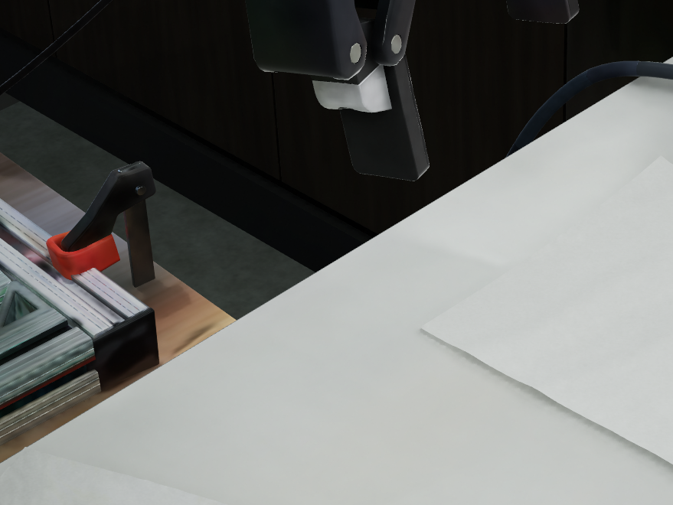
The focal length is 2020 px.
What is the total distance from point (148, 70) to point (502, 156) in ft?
2.04

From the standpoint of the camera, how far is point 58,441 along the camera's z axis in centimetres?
91.3

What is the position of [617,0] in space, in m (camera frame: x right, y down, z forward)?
(0.264, -0.237, 1.893)

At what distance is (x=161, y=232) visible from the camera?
8.409 ft

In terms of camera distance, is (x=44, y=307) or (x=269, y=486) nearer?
(x=269, y=486)

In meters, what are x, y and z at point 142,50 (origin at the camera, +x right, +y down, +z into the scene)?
(-0.247, -0.256, 2.559)

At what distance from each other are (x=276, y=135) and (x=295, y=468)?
60.95 inches

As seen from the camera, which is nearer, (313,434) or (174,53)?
(313,434)

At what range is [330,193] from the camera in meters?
2.39

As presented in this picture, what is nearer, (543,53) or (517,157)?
(517,157)

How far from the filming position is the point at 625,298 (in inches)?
38.44

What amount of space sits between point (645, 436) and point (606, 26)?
1076mm

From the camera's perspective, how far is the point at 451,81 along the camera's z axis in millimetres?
2128

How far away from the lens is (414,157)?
549mm

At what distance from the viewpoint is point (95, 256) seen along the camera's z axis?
1.14 metres

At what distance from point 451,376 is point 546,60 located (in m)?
1.11

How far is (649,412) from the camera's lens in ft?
2.97

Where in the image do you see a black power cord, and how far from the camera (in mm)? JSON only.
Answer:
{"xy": [584, 81], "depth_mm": 1165}
